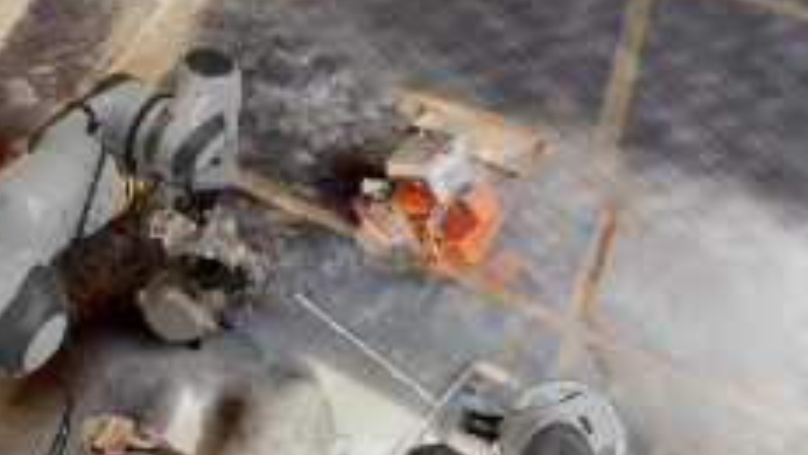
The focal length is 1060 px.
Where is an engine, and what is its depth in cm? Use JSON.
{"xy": [190, 295], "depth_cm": 169.7}
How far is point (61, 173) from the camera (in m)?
1.134
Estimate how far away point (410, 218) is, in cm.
183.5
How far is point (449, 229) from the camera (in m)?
1.797
